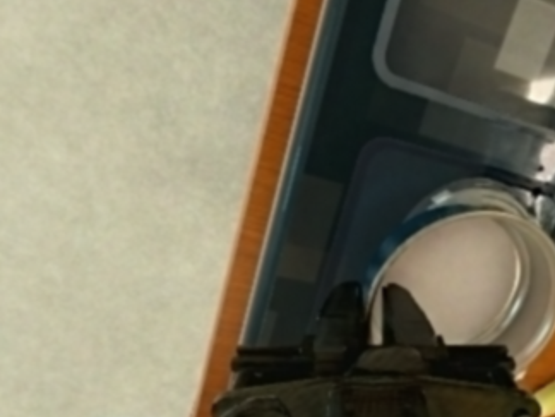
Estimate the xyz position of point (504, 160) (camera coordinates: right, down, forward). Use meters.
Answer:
(0.124, -0.026, 0.187)

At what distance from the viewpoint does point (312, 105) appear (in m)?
0.186

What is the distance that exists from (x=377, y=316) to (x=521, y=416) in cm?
9.1

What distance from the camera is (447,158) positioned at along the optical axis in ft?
0.620

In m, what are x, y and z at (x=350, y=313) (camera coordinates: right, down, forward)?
(0.031, 0.040, 0.146)

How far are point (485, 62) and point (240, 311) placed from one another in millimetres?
216

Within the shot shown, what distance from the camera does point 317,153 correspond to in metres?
0.191

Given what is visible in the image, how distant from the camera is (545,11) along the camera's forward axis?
194mm

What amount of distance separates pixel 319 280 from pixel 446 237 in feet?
0.234

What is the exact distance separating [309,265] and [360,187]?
49 millimetres

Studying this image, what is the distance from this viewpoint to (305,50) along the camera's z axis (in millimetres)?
218

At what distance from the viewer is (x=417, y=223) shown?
0.163 m

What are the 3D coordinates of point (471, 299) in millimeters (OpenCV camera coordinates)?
(106, 48, 188)

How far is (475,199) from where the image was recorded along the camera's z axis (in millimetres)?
189

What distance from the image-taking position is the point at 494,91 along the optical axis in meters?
0.209

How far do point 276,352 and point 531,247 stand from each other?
12.8cm

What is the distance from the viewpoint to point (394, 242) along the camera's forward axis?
165 mm
